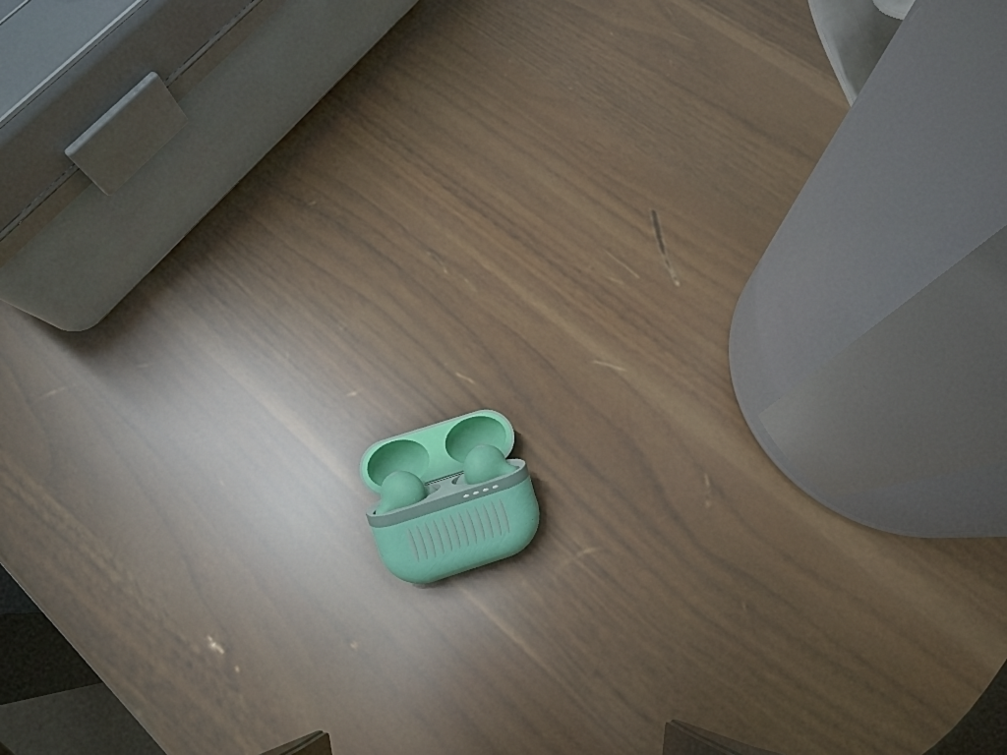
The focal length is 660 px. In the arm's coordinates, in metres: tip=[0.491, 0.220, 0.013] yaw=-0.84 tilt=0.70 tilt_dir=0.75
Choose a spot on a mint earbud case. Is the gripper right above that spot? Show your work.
Mint earbud case: pixel (425, 537)
Spot straight below the gripper: (501, 686)
Error right in the image ≈ -0.025 m
Error up in the image ≈ 0.052 m
Image right, in the arm's axes = (cos(yaw), sin(yaw)) = (cos(-0.84), sin(-0.84)) = (0.667, -0.745)
Image up, in the arm's axes = (-sin(yaw), cos(yaw)) = (0.745, 0.667)
Move = error right * image right + error up * image up = -0.025 * (0.667, -0.745) + 0.052 * (0.745, 0.667) = (0.022, 0.053) m
Goal = tip + move = (0.491, 0.220) + (0.022, 0.053) = (0.513, 0.273) m
Length of the move = sqrt(0.022^2 + 0.053^2) = 0.057 m
Lined up (within 0.02 m)? 0.057 >= 0.02, so no
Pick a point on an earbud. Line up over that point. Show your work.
Earbud: pixel (408, 486)
Spot straight below the gripper: (501, 686)
Error right in the image ≈ -0.030 m
Error up in the image ≈ 0.068 m
Image right, in the arm's axes = (cos(yaw), sin(yaw)) = (cos(-0.84), sin(-0.84)) = (0.667, -0.745)
Image up, in the arm's axes = (-sin(yaw), cos(yaw)) = (0.745, 0.667)
Move = error right * image right + error up * image up = -0.030 * (0.667, -0.745) + 0.068 * (0.745, 0.667) = (0.031, 0.068) m
Goal = tip + move = (0.491, 0.220) + (0.031, 0.068) = (0.522, 0.288) m
Length of the move = sqrt(0.031^2 + 0.068^2) = 0.075 m
Already lined up (within 0.02 m)? 0.075 >= 0.02, so no
